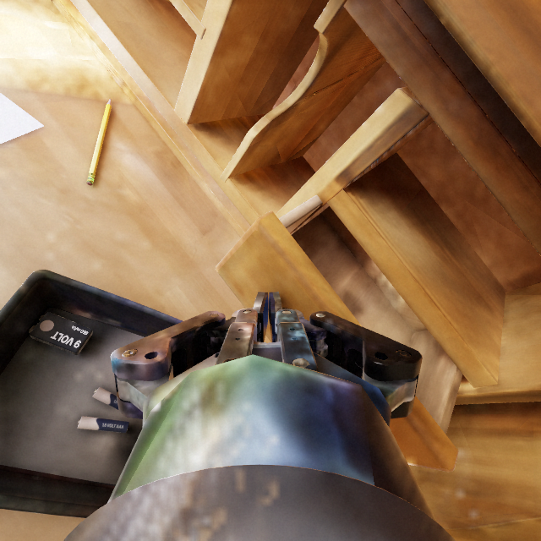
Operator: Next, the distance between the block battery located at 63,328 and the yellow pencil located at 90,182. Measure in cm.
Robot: 19.7 centimeters.
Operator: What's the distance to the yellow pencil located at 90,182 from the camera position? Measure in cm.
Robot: 36.4 centimeters.
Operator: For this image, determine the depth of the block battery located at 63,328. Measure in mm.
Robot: 277 millimeters.
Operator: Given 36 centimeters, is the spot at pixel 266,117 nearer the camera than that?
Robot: Yes.
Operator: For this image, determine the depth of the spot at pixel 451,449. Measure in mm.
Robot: 182 millimeters.
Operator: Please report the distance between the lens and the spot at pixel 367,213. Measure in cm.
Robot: 21.8 centimeters.
